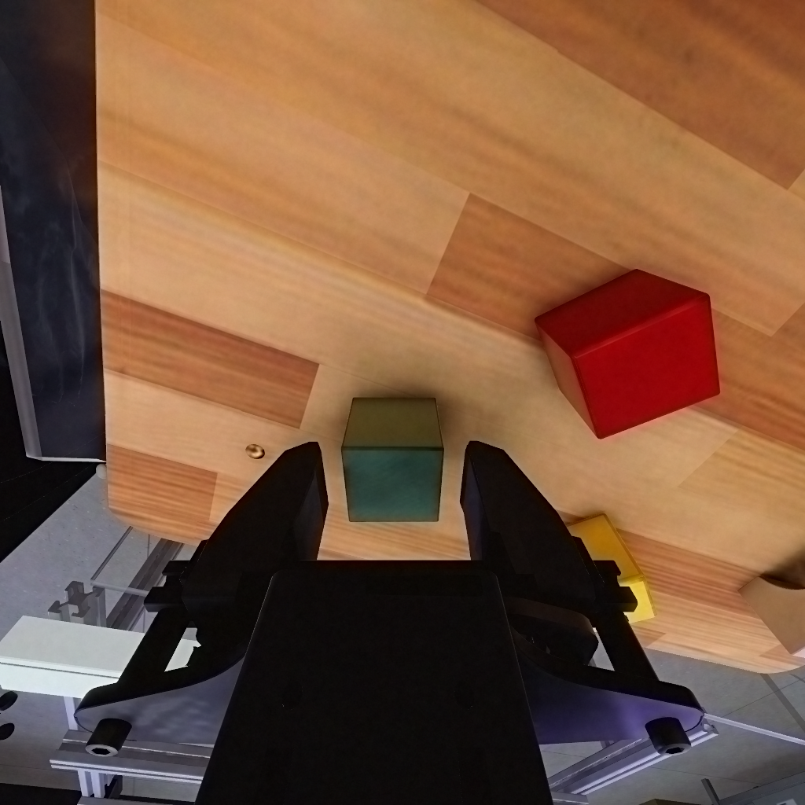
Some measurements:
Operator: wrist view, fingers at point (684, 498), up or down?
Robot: down
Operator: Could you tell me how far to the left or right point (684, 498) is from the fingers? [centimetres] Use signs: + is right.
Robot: 11.9
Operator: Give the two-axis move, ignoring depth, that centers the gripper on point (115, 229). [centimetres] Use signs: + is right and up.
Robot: (-7.4, 6.9)
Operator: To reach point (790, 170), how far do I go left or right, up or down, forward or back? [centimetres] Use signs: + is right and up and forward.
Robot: (9.9, 8.2, 1.6)
